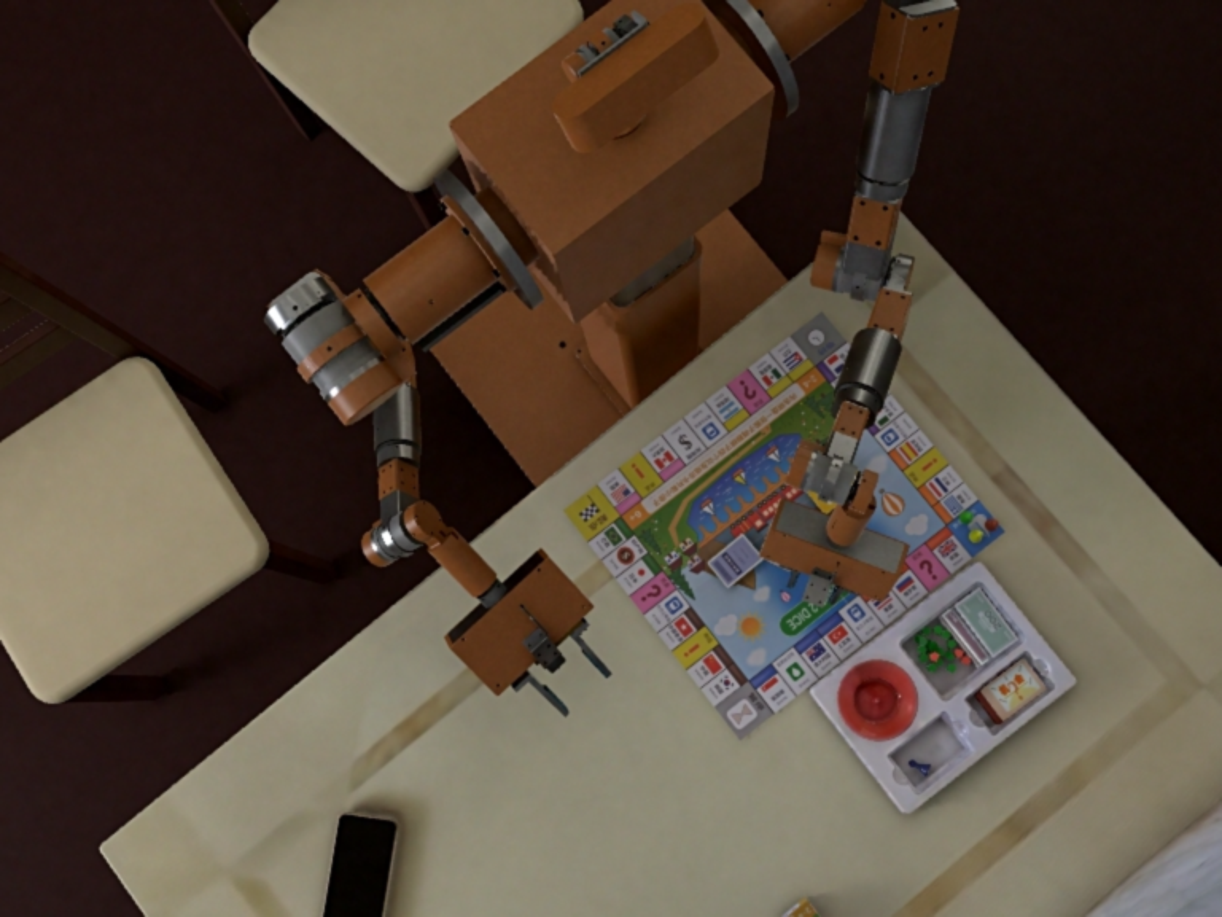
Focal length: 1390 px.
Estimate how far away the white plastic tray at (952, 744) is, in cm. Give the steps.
Physical span ~ 27.7 cm
Edges: (856, 753), (1027, 620)
Span in the image = sqrt((1027 - 856)**2 + (753 - 620)**2) = 217 px
Depth = focal length * physical span / span in the image = 1390 * 27.7 / 217 = 177.4 cm
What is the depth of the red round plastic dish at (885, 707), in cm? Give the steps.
Physical span ~ 10.3 cm
Edges: (877, 659), (877, 741)
Span in the image = 741 - 659 = 82 px
Depth = focal length * physical span / span in the image = 1390 * 10.3 / 82 = 174.6 cm
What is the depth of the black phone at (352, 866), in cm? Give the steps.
Physical span ~ 7.9 cm
Edges: (331, 863), (391, 872)
Span in the image = sqrt((391 - 331)**2 + (872 - 863)**2) = 61 px
Depth = focal length * physical span / span in the image = 1390 * 7.9 / 61 = 180.0 cm
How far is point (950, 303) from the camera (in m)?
1.865
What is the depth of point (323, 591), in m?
2.609
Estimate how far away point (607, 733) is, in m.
1.797
